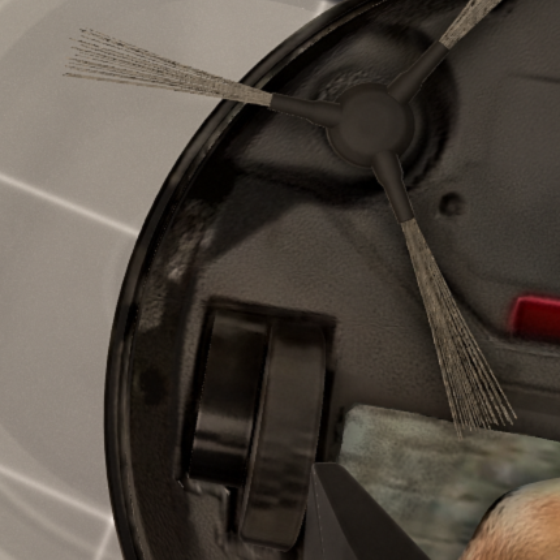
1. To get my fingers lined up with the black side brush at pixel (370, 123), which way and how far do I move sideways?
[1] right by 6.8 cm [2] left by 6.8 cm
[1] right by 6.8 cm
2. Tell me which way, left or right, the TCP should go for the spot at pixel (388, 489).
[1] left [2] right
[2] right
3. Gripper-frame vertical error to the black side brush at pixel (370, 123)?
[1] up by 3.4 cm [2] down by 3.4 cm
[2] down by 3.4 cm
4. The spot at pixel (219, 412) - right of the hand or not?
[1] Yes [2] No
[1] Yes
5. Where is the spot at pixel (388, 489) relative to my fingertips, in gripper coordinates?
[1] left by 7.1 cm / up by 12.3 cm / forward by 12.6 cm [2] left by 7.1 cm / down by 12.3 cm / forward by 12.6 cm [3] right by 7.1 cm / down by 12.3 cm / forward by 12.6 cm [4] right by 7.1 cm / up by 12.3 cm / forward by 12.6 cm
[3] right by 7.1 cm / down by 12.3 cm / forward by 12.6 cm
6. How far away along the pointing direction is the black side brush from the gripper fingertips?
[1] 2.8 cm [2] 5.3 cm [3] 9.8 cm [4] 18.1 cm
[4] 18.1 cm
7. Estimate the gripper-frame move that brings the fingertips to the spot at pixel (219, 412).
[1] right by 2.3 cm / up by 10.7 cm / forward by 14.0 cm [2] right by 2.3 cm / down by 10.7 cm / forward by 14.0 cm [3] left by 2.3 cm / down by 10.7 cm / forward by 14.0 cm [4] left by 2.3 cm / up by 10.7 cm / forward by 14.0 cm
[2] right by 2.3 cm / down by 10.7 cm / forward by 14.0 cm
